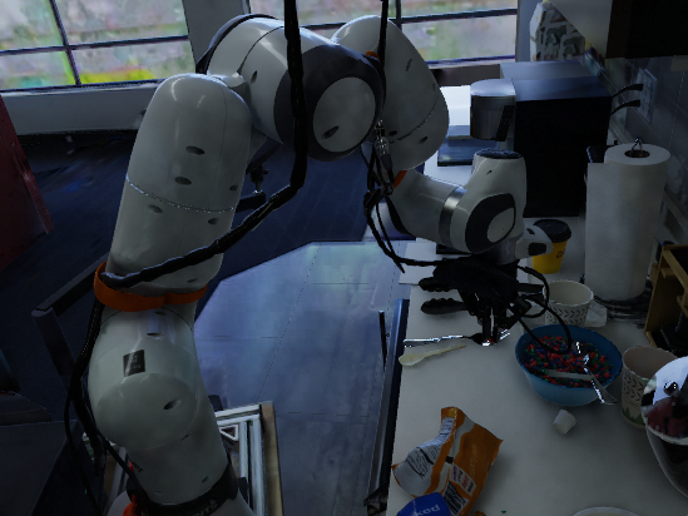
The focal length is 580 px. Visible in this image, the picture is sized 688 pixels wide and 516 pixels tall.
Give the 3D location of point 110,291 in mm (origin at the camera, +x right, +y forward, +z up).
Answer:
(-235, 586, -34)

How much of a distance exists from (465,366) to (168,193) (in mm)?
758

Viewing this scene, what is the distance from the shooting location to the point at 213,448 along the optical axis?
69.9 centimetres

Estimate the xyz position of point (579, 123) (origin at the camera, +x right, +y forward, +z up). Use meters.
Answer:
(0.584, 1.466, 0.334)

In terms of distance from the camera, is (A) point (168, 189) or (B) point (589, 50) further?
(B) point (589, 50)

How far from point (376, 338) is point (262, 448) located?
167.9 centimetres

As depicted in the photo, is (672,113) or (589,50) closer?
(672,113)

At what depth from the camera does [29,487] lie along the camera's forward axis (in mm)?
711

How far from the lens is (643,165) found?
1059 mm

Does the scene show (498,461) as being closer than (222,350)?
Yes

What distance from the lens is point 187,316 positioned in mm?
656

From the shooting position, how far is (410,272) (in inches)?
56.10

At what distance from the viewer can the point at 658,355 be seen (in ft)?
3.10

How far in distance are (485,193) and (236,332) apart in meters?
2.09

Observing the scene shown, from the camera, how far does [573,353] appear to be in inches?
41.40

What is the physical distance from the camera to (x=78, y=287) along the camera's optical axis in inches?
38.20

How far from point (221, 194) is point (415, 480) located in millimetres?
553
